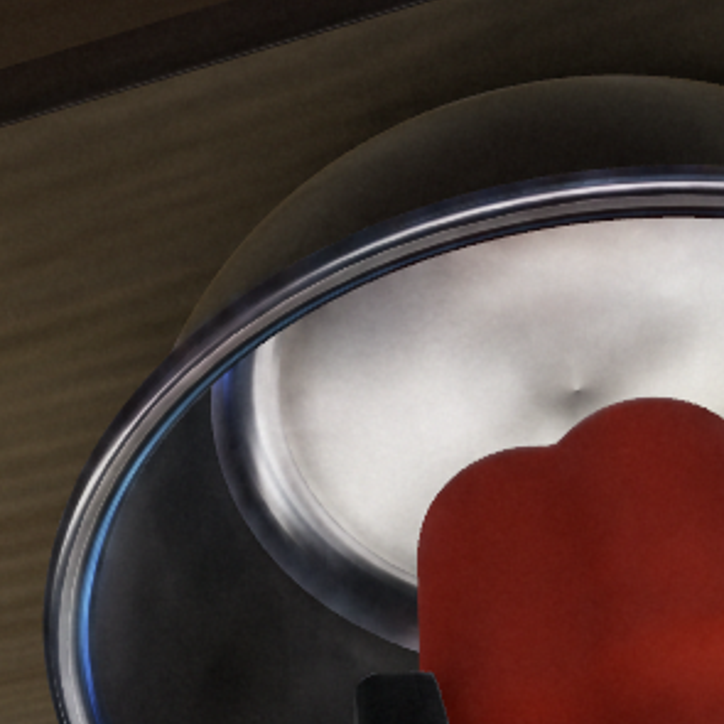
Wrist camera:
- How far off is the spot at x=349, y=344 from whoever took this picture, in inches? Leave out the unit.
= 8.9
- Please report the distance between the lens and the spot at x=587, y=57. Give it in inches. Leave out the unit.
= 8.0
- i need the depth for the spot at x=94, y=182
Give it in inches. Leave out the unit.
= 8.4
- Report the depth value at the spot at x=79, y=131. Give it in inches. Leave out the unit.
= 8.2
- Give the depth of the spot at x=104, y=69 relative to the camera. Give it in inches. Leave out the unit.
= 8.3
